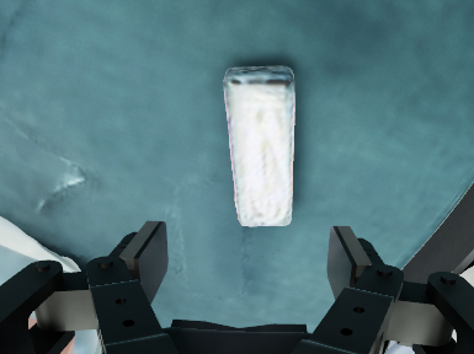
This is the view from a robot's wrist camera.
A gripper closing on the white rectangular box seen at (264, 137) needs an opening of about 0.04 m.
